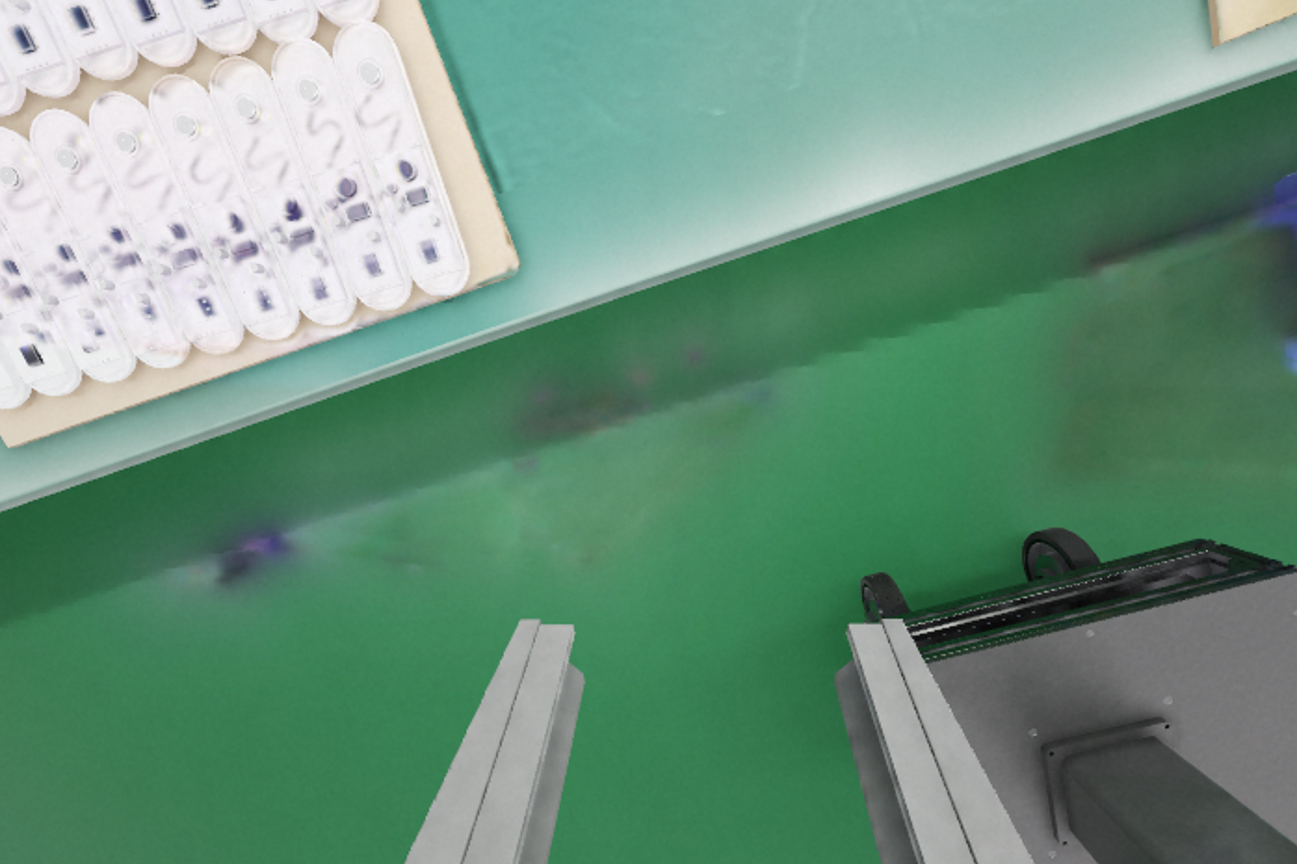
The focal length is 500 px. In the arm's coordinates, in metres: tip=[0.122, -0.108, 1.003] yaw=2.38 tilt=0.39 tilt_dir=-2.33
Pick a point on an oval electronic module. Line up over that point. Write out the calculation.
Oval electronic module: pixel (316, 91)
Where the gripper would land: (697, 412)
Offset right in the picture ≈ -0.215 m
Offset up in the picture ≈ 0.219 m
Picture right, in the arm's axes = (cos(yaw), sin(yaw)) = (cos(2.38), sin(2.38)) = (-0.724, 0.690)
Picture up, in the arm's axes = (-sin(yaw), cos(yaw)) = (-0.690, -0.724)
Move = offset right * picture right + offset up * picture up = -0.215 * (-0.724, 0.690) + 0.219 * (-0.690, -0.724) = (0.005, -0.307) m
New position = tip + move = (0.122, -0.108) + (0.005, -0.307) = (0.127, -0.415) m
Length of the move = sqrt(0.005^2 + (-0.307)^2) = 0.307 m
Lined up before moving (within 0.02 m)? 0.307 >= 0.02, so no
